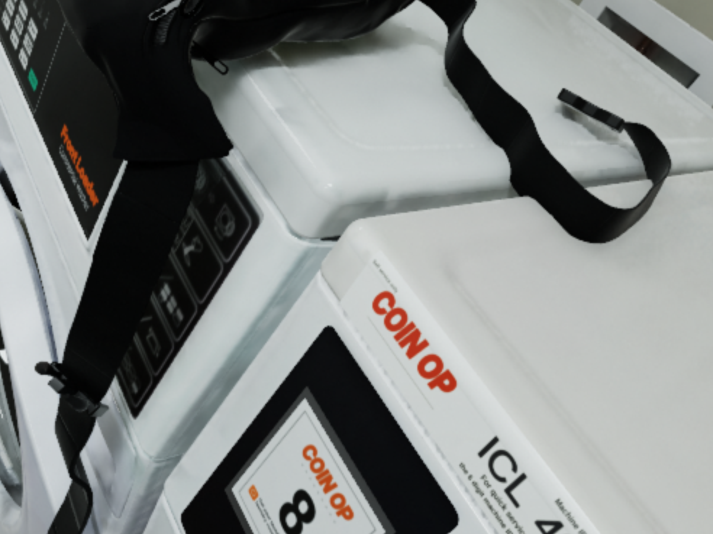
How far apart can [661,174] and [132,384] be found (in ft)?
1.389

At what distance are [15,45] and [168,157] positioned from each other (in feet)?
1.380

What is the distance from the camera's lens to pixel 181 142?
11.47 inches

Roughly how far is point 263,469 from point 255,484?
12mm

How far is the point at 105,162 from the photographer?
18.53 inches

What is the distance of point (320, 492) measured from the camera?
31.9 centimetres

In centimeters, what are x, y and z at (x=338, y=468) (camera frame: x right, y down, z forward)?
(-0.9, 9.9, 31.1)

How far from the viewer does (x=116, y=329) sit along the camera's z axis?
34.7 centimetres

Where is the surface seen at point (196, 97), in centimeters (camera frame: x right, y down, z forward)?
(-7.4, -7.8, 28.5)

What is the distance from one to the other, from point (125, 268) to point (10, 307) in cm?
33.4

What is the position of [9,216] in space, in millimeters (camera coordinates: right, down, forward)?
(-350, -51, 625)

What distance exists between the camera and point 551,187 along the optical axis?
15.04 inches

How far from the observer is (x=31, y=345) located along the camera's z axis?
1.904ft

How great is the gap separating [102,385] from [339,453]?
0.546 ft

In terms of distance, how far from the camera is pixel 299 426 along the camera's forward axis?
32.9cm

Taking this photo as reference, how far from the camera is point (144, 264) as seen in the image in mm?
319

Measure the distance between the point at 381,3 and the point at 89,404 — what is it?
0.325 meters

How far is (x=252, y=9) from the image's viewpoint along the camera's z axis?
1.083 ft
